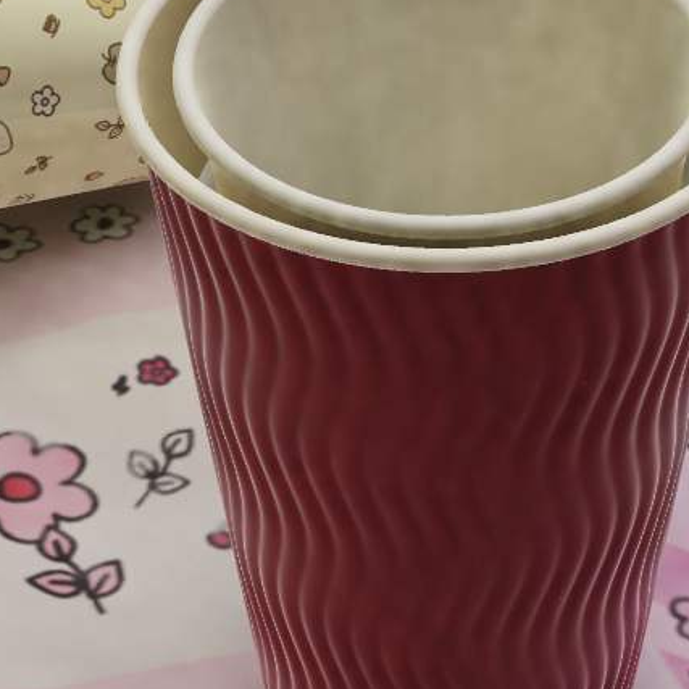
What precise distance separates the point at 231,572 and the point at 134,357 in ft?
0.191

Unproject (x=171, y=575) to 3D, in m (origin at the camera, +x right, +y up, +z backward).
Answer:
(-0.031, -0.041, -0.428)

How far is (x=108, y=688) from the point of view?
1.324 ft

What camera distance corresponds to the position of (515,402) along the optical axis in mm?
309

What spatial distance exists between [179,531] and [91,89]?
91mm

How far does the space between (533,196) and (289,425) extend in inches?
2.63

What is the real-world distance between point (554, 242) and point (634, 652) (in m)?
0.109

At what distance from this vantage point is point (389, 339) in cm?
30.0

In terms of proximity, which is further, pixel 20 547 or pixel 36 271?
pixel 36 271

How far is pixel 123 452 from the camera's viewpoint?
0.452 metres

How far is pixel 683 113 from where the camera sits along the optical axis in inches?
12.77

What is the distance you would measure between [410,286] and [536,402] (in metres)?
0.028

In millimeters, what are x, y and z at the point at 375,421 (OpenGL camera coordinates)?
(4, -10, -313)

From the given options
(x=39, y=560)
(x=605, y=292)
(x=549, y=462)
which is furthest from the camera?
(x=39, y=560)

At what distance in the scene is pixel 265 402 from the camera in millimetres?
322

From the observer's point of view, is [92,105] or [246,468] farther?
[92,105]

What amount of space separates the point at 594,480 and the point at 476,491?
0.017 metres

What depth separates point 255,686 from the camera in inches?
16.06

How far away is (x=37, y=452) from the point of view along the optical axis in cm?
45.3

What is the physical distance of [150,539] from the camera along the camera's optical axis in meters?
0.436

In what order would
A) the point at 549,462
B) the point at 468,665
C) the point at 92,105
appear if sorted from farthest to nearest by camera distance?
the point at 92,105, the point at 468,665, the point at 549,462

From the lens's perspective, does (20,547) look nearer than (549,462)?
No

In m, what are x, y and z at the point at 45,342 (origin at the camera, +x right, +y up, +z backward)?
(-0.059, 0.000, -0.471)
